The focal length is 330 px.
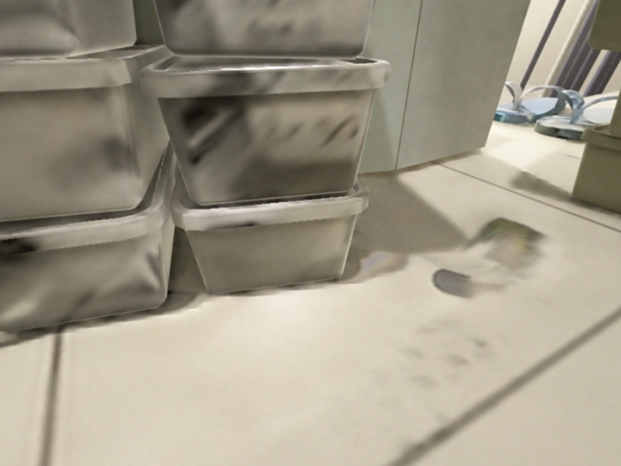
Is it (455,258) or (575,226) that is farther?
(575,226)

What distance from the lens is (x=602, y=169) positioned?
12.78 inches

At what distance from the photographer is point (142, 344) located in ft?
0.604

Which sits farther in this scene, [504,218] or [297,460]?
[504,218]

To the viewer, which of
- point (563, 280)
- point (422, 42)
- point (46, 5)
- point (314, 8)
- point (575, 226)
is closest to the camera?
point (46, 5)

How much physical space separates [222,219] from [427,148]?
323 mm

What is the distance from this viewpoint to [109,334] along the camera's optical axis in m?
0.189

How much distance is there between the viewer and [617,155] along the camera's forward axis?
31.2 cm

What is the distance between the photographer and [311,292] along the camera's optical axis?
0.741ft

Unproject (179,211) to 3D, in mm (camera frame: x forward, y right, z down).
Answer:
(177, -72, -11)

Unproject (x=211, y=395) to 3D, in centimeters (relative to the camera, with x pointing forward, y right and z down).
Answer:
(16.0, -4.9, 7.9)

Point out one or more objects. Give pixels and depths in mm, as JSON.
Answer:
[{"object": "slipper", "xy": [549, 124], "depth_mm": 566}]

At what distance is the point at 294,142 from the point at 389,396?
134 mm

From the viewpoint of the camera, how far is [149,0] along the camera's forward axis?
0.850 feet

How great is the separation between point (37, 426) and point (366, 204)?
199 mm

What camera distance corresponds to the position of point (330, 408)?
15.7cm

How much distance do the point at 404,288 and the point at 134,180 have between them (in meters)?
0.180

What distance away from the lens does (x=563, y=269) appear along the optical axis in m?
0.255
